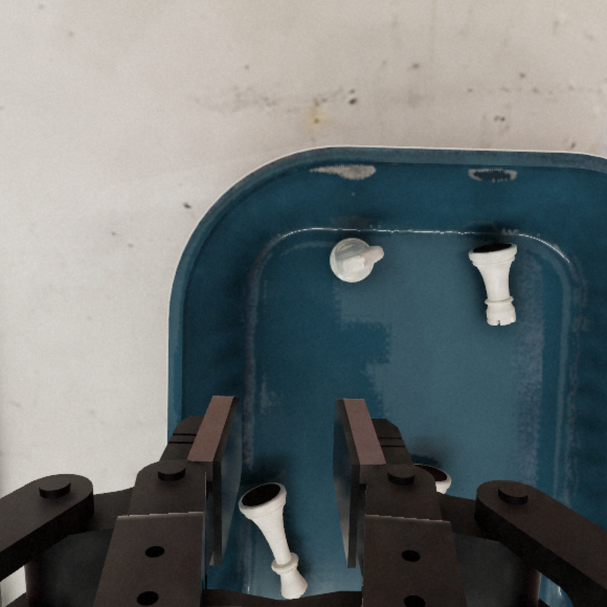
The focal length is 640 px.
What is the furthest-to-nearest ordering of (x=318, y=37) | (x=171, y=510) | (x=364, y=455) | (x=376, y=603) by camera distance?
(x=318, y=37) > (x=364, y=455) > (x=171, y=510) > (x=376, y=603)

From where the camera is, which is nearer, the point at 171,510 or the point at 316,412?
the point at 171,510

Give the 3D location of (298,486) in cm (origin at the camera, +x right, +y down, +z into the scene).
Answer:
(-0.2, 7.2, 25.3)

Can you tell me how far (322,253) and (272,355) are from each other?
4.4cm

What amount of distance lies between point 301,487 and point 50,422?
0.336 feet

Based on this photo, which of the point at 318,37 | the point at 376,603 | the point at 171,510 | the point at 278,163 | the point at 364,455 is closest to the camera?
the point at 376,603

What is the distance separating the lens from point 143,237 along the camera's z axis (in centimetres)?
24.9

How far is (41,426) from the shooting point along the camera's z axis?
25.3 cm

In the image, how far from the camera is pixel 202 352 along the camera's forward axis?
8.11 inches

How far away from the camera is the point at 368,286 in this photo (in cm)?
24.8

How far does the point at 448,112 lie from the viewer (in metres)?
0.247

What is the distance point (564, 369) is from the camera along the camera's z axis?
25.1cm

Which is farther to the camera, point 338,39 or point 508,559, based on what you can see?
point 338,39

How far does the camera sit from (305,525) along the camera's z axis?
0.834 feet

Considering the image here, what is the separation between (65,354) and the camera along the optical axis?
252 mm

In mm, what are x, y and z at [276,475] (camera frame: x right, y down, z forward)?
(-11, 68, 253)

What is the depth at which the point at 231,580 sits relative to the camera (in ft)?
0.817

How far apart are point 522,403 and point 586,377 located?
0.084 feet

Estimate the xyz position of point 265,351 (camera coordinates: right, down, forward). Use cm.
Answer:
(-1.5, 1.8, 24.9)

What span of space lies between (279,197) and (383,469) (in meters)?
0.116

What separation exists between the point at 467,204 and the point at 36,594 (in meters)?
0.181

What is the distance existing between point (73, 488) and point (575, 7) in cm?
24.5

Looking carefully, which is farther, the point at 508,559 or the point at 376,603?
the point at 508,559
